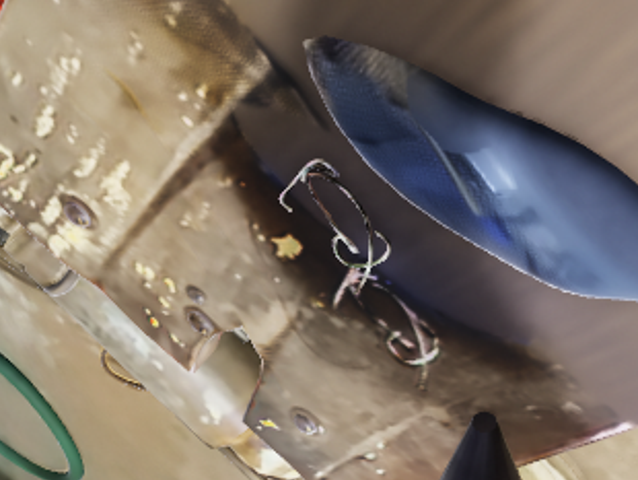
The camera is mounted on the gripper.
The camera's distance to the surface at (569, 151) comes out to 0.359 m.
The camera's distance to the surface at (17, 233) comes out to 1.303 m.
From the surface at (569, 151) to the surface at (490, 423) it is 0.287 m.
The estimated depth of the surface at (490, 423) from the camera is 0.084 m.
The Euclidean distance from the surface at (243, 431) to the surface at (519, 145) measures 1.032 m.
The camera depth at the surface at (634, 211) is 0.356 m.
